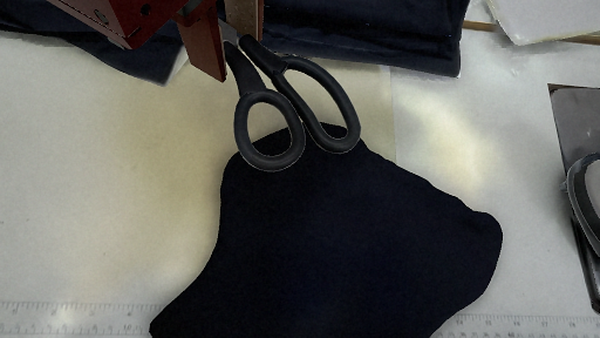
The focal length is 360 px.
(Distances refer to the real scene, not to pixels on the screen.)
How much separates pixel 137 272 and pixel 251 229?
91mm

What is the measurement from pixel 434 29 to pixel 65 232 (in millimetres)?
354

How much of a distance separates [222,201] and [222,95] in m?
0.10

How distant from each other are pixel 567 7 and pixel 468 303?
13.26 inches

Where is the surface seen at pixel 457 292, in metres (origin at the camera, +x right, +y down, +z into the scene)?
(0.126, 0.099, 0.291)

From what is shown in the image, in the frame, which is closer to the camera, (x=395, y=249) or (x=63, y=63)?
(x=395, y=249)

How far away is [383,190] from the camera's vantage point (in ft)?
1.00

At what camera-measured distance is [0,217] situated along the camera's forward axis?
0.27m

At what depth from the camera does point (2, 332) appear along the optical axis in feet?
0.82

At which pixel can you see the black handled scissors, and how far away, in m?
(240, 68), 0.210 m

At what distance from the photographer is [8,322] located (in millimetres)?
251

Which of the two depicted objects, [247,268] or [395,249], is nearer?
[247,268]

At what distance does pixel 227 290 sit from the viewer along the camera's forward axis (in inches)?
10.29

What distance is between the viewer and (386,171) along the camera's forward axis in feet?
1.02

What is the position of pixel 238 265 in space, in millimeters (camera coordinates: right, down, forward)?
(-45, 71, 268)

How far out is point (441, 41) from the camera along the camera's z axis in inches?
13.70

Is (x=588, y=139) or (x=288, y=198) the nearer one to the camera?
(x=288, y=198)

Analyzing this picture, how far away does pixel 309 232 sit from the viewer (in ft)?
0.93
